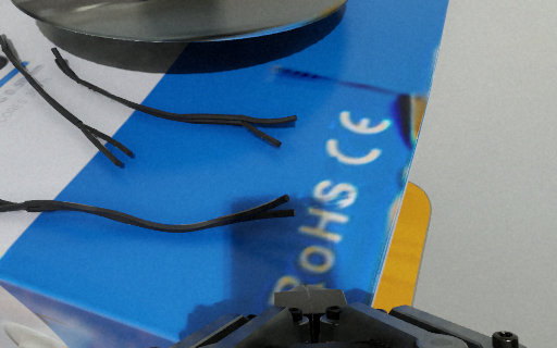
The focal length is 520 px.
What distance along the pointing axis separates the jaws from the dark grey strand near (215, 120)?
1) 0.01 m
2) 0.04 m
3) 0.02 m
4) 0.08 m

4)

How much left-right adjustment before the fingers are lined up with the dark grey strand near (215, 120)?
1) 0.05 m right
2) 0.05 m left

2)

Point the gripper at the dark grey strand near (215, 120): going by the camera picture, up or down?
1) up
2) down

1)

